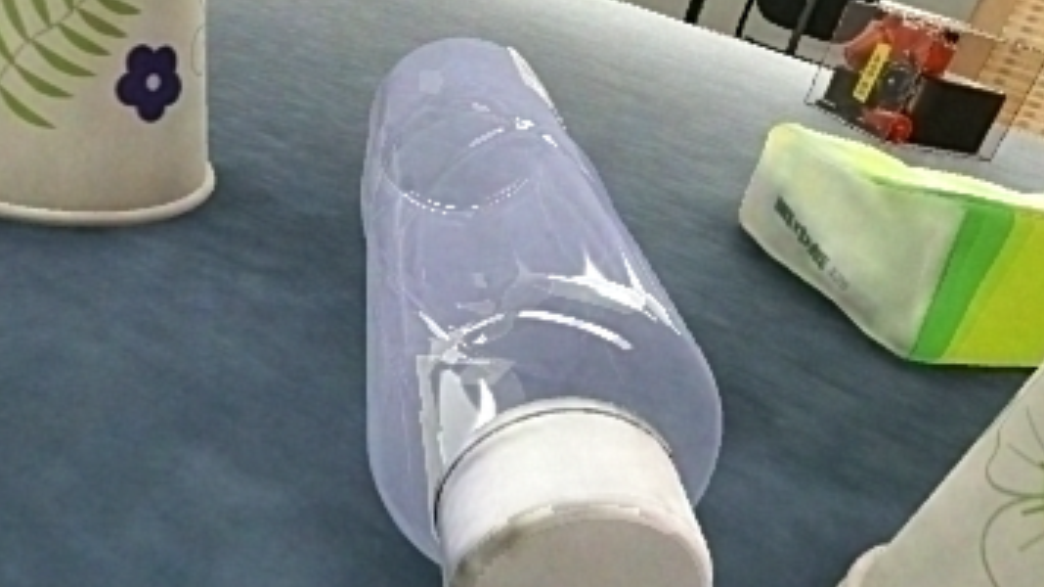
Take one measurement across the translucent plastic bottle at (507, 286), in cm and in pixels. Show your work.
Real size ≈ 4.5 cm
Endpoints: (367, 317), (644, 256)
Size in the image = sqrt((644 - 367)^2 + (317 - 256)^2) = 284 px
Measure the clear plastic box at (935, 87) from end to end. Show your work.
Real size ≈ 13.6 cm
Endpoints: (827, 52), (1014, 114)
Size in the image = sqrt((1014 - 827)^2 + (114 - 52)^2) = 197 px
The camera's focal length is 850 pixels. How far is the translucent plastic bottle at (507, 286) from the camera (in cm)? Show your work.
Depth = focal length * real size / size in the image = 850 * 4.5 / 284 = 13.5 cm
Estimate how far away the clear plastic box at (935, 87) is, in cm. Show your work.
Depth = focal length * real size / size in the image = 850 * 13.6 / 197 = 58.7 cm
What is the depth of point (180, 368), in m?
0.16
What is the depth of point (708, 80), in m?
0.62
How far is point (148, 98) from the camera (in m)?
0.20
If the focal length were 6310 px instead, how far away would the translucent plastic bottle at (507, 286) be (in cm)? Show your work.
Depth = focal length * real size / size in the image = 6310 * 4.5 / 284 = 100.0 cm
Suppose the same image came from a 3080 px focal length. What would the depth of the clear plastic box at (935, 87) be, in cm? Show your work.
Depth = focal length * real size / size in the image = 3080 * 13.6 / 197 = 212.6 cm
